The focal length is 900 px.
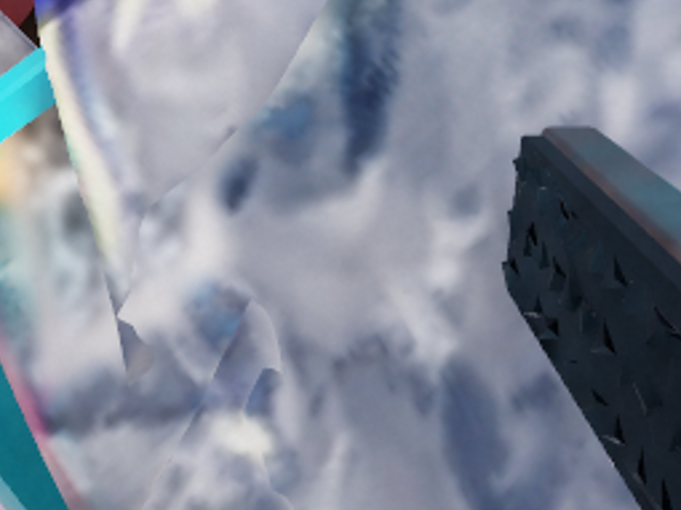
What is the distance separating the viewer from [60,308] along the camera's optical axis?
14.7cm

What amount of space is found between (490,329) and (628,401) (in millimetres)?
68

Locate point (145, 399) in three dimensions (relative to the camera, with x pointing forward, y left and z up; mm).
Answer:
(145, 31, -23)

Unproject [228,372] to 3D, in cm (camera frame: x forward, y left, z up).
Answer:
(14.4, 1.8, -1.8)

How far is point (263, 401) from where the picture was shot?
144 mm

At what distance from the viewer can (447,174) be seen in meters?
0.140

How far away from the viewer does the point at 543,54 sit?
14.9cm

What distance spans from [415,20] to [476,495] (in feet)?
0.239

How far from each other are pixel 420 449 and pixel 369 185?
40mm

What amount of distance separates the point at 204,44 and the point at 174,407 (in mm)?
59

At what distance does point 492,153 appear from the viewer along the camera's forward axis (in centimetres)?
14.2

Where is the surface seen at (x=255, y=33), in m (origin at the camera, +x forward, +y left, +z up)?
(0.144, 0.014, 0.036)

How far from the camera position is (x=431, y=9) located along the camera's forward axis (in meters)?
0.147

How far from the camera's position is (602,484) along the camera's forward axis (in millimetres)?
135

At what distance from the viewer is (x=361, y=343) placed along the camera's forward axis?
0.143m

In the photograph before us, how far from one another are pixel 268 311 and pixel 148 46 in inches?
1.85

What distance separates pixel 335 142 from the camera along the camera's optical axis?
0.464 ft

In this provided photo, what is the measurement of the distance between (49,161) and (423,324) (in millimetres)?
68
